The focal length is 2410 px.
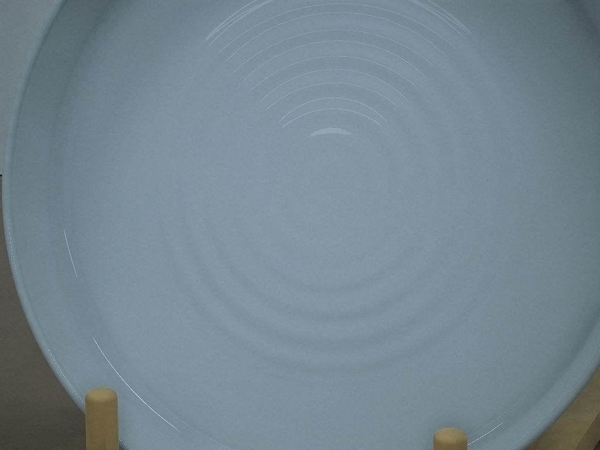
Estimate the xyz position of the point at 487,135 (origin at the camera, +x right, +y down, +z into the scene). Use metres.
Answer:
(0.051, -0.024, 0.654)

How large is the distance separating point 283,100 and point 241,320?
0.062m

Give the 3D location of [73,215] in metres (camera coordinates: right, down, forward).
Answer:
(-0.065, -0.003, 0.691)

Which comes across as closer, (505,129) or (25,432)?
(505,129)

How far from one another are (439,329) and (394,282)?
0.018 metres

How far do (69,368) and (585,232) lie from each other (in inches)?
5.85

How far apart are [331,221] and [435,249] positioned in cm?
3.0

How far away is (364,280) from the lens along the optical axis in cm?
66.1

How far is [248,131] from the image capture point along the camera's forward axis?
0.674m

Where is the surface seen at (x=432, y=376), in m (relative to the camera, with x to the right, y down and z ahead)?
(0.036, 0.041, 0.655)

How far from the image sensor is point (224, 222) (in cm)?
67.5

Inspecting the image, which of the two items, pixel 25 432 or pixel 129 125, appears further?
pixel 25 432

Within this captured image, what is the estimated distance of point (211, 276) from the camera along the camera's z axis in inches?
26.59

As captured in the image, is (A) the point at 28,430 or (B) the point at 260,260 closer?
(B) the point at 260,260

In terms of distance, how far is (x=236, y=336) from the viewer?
0.673m

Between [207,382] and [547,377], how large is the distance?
3.83 inches

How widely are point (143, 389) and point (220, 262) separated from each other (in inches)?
1.68

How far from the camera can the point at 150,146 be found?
0.684 meters

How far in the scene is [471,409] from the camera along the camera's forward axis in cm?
65.1

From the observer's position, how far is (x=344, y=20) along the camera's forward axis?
66.8 cm

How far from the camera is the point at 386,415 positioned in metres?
0.659
